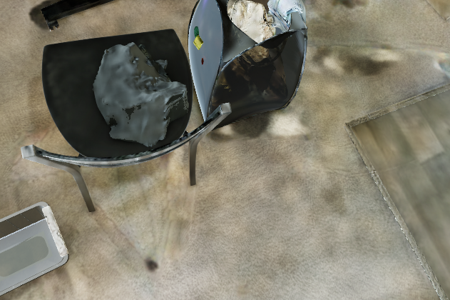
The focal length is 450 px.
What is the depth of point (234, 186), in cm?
192.6
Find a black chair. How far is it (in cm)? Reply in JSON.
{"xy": [88, 125], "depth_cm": 142.5}
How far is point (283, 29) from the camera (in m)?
1.807
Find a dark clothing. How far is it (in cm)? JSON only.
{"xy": [137, 116], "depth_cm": 140.3}
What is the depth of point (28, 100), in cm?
189.3
